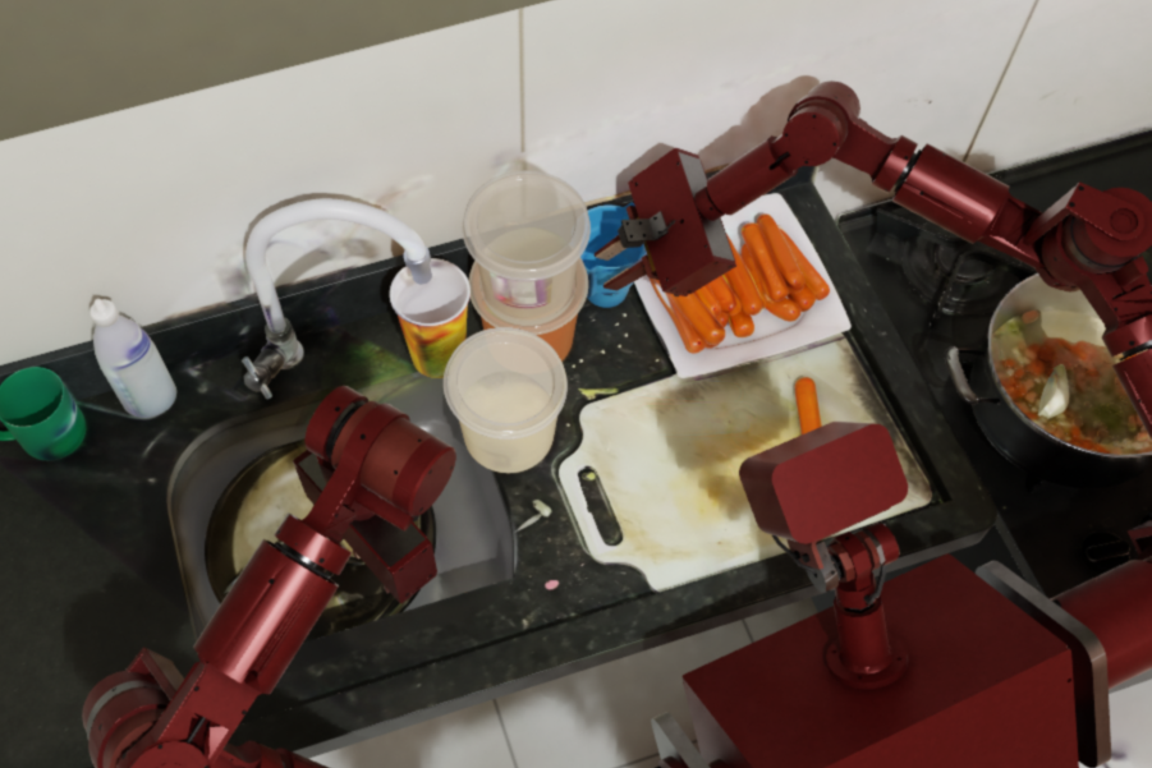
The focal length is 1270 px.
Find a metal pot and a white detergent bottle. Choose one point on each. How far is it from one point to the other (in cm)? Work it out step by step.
Metal pot: at (1020, 446), depth ~ 146.3 cm
White detergent bottle: at (129, 375), depth ~ 142.4 cm
Offset in the image plane ~ 102.2 cm
Depth offset = 146.3 - 142.4 = 3.9 cm
Straight-line distance = sqrt(offset in the image plane**2 + depth offset**2) = sqrt(102.2**2 + 3.9**2) = 102.3 cm
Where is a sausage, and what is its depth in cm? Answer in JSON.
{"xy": [755, 242], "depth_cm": 155.9}
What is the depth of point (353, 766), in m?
2.307
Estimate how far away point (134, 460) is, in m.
1.486
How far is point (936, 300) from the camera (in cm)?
167.2
